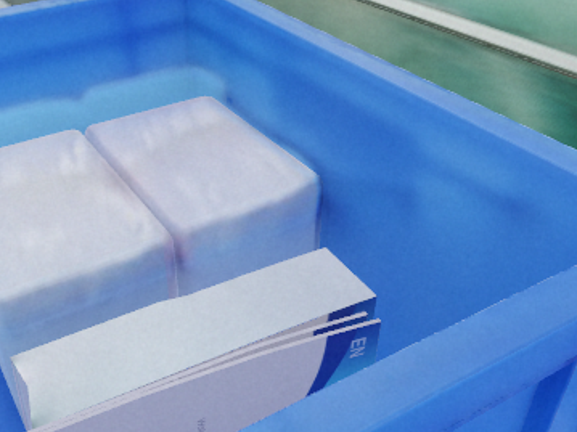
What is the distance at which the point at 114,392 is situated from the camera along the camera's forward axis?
0.738 ft

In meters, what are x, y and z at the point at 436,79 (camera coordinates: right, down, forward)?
(0.154, -0.143, 0.727)

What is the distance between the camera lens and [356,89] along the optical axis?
31.6 cm

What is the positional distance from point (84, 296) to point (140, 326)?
0.176 ft

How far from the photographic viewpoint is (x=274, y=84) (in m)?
0.373

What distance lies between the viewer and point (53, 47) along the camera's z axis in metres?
0.391

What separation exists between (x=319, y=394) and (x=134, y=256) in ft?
0.549

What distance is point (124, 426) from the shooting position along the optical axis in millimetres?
226

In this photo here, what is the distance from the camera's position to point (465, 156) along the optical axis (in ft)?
0.895

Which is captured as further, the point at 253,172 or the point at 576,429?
the point at 253,172

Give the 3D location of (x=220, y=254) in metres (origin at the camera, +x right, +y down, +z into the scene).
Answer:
(-0.034, 0.019, 0.333)

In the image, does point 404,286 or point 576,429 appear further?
point 404,286

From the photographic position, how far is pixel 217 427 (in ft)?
0.818

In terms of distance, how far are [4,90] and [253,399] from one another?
0.249 m

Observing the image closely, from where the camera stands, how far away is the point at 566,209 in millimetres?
242

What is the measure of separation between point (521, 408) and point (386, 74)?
151 millimetres

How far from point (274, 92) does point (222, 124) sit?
42 mm

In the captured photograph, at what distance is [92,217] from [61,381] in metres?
0.108

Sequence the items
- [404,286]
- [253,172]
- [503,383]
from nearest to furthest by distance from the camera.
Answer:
[503,383]
[404,286]
[253,172]

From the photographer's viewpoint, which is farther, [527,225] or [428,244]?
[428,244]

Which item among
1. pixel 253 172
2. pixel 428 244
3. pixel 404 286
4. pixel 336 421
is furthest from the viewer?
pixel 253 172

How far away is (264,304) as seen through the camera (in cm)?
26.4

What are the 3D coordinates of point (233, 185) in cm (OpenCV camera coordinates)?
(-2.8, -1.6, 34.4)
